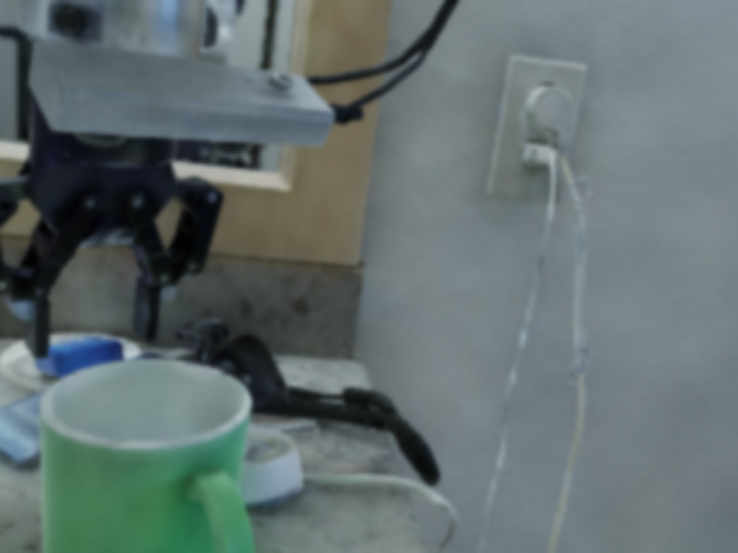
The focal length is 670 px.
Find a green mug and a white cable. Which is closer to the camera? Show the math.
Green mug: at (181, 518), depth ≈ 23.8 cm
White cable: at (534, 155), depth ≈ 52.5 cm
Comparison: 23.8 < 52.5
Answer: green mug
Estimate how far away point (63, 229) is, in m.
0.36
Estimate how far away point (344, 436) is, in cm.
42.9
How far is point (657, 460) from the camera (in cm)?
66.1
